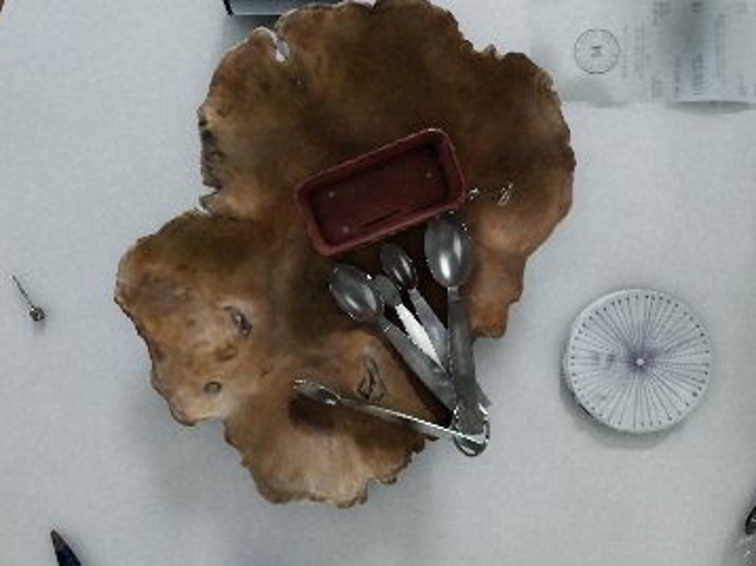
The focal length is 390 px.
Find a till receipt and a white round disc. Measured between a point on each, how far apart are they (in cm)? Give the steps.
Till receipt: at (674, 34), depth: about 28.7 cm
White round disc: at (626, 387), depth: about 28.2 cm
Difference across the image: about 25.9 cm
Depth difference = 28.7 - 28.2 = 0.5 cm
Total distance = sqrt(difference across the image^2 + depth difference^2) = sqrt(25.9^2 + 0.5^2) = 25.9 cm
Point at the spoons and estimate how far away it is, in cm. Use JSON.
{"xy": [448, 366], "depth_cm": 24.8}
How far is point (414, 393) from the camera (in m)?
0.251
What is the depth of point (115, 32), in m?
0.293
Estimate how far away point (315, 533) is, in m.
0.295
